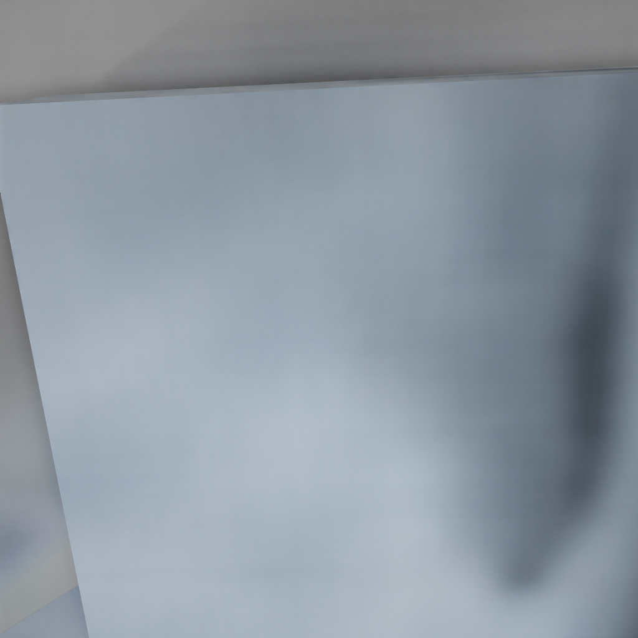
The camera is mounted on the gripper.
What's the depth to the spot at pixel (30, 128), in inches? approximately 2.8 inches
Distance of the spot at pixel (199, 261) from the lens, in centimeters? approximately 7.4 centimeters
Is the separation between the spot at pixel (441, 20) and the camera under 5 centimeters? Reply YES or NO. NO
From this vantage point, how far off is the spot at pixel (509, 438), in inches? approximately 3.1 inches
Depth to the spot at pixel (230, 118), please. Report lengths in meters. approximately 0.070 meters
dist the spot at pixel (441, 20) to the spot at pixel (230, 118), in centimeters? approximately 3.6 centimeters
